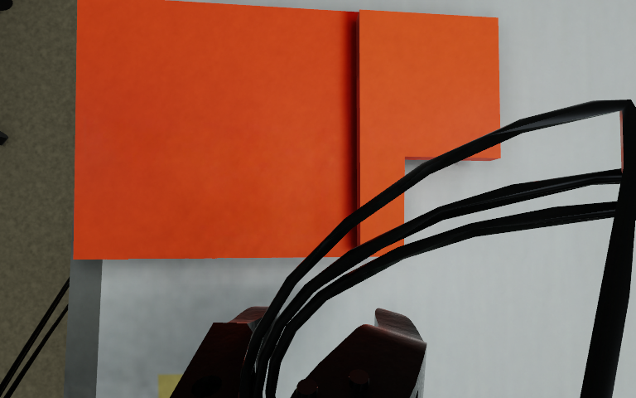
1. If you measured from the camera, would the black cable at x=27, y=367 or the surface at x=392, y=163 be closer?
surface at x=392, y=163
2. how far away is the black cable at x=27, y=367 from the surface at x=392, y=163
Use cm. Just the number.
35.6
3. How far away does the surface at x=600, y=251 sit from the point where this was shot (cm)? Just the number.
14.7
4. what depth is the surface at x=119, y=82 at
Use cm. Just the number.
12.4
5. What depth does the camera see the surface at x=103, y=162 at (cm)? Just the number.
12.2
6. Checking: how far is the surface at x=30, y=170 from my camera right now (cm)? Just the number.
82.5
